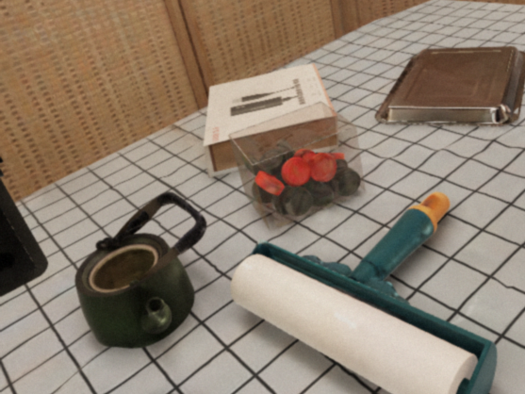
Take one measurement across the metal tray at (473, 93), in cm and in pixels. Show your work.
Actual size ≈ 18.0 cm
Edge pixels: (394, 84), (523, 87)
Size in pixels = √((523 − 394)² + (87 − 84)²) = 129 px
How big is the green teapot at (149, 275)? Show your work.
Actual size ≈ 11.6 cm
Edge pixels: (87, 323), (203, 235)
Size in pixels = √((203 − 87)² + (323 − 235)²) = 146 px
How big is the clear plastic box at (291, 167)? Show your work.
Actual size ≈ 13.2 cm
Edge pixels: (243, 185), (359, 143)
Size in pixels = √((359 − 243)² + (185 − 143)²) = 123 px
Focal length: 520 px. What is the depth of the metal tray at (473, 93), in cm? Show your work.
Depth = focal length × actual size ÷ size in pixels = 520 × 18.0 ÷ 129 = 72.6 cm
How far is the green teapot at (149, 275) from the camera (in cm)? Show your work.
Depth = focal length × actual size ÷ size in pixels = 520 × 11.6 ÷ 146 = 41.3 cm
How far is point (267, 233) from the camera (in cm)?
52.4
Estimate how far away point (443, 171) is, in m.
0.56
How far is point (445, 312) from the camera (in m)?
0.40
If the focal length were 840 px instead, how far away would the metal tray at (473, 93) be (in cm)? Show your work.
Depth = focal length × actual size ÷ size in pixels = 840 × 18.0 ÷ 129 = 117.2 cm
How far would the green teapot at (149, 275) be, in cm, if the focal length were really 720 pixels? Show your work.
Depth = focal length × actual size ÷ size in pixels = 720 × 11.6 ÷ 146 = 57.2 cm
